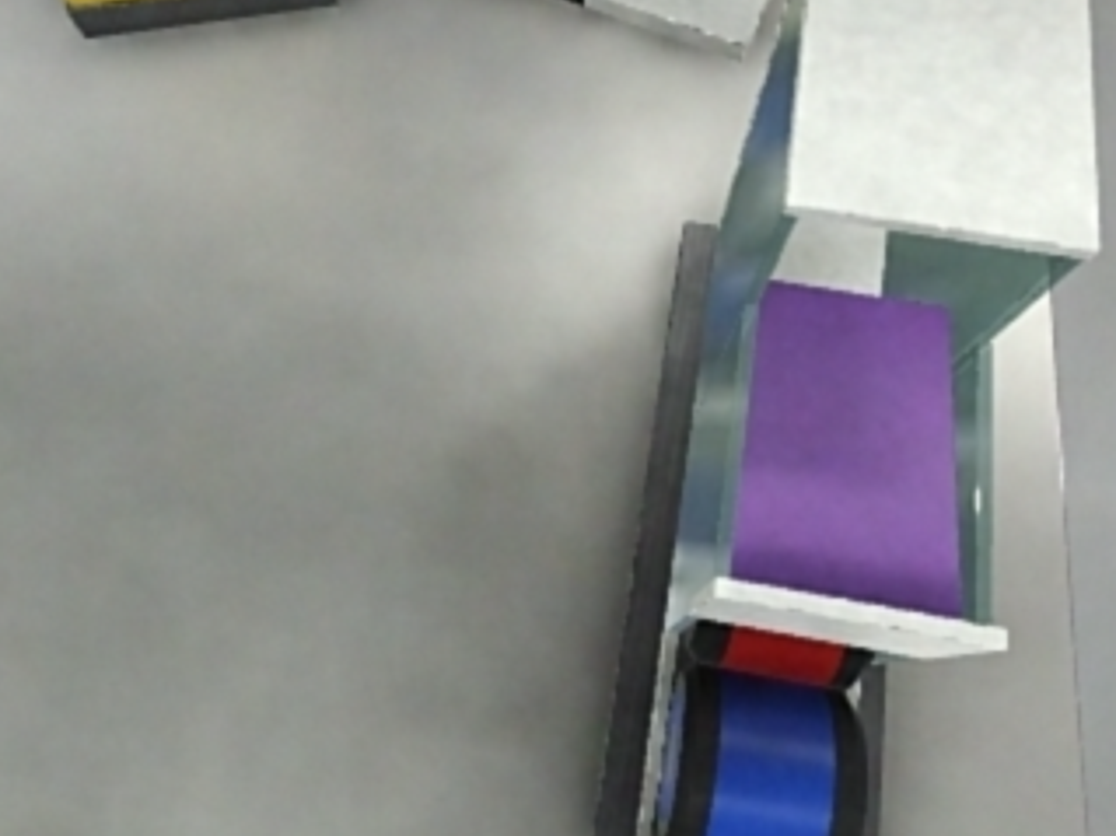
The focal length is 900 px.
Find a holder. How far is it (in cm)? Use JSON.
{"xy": [981, 82], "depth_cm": 13.9}
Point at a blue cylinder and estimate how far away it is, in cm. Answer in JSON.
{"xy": [767, 746], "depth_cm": 17.2}
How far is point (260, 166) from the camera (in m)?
0.282
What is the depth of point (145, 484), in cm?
24.4
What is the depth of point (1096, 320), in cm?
112.9
